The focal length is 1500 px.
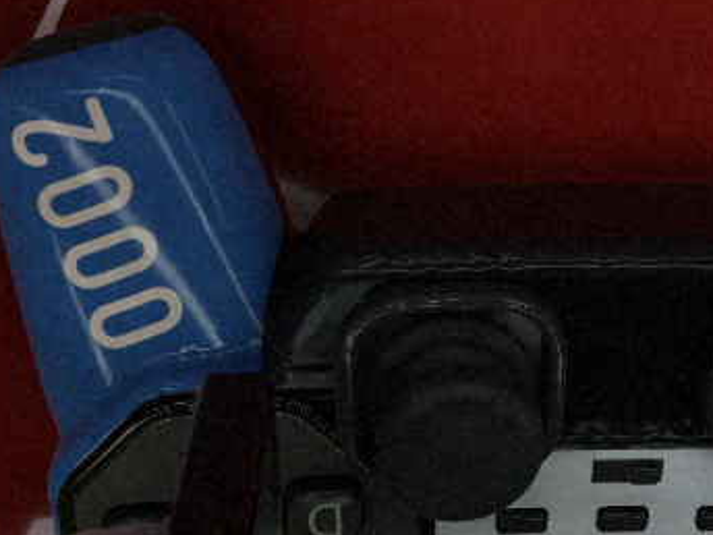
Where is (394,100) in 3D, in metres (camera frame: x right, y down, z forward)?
(0.005, -0.022, 0.197)

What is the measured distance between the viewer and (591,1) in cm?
19.1

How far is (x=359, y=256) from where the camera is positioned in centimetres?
17.0

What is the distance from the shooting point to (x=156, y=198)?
175mm

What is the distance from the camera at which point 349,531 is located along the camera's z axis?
178 mm

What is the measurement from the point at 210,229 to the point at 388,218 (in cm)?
2.1

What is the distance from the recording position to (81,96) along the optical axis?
0.175 m

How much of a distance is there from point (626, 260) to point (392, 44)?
4.5 cm

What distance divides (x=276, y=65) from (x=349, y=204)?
0.025 meters

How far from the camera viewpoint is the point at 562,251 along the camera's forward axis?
0.170m

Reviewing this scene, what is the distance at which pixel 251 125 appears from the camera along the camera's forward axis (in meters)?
0.187

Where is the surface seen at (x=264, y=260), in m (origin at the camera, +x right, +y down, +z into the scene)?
(-0.011, -0.001, 0.179)

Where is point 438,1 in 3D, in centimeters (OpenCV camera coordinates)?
(1.0, -3.4, 19.1)

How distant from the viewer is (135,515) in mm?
177

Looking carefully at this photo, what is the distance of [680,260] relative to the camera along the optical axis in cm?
17.0

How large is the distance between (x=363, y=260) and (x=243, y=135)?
2.4 centimetres
